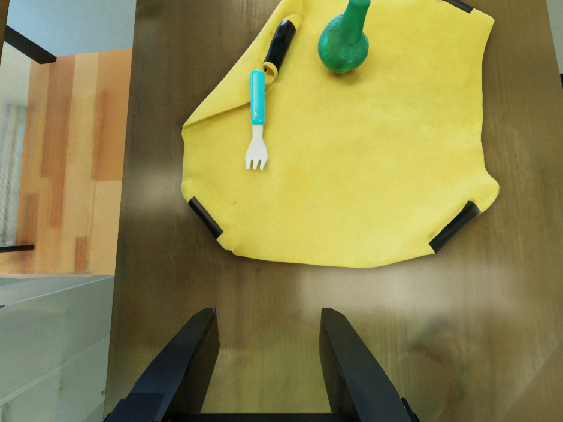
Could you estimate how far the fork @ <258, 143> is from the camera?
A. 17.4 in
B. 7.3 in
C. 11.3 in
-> B
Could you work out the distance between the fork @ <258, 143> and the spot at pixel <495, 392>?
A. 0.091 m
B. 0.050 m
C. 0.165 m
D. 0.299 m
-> D
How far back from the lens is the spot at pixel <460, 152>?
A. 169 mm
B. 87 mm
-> A
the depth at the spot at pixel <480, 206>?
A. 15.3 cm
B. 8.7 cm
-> A
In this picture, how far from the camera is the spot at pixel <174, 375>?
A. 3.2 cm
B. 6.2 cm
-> B
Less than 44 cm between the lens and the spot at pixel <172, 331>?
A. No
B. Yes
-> B
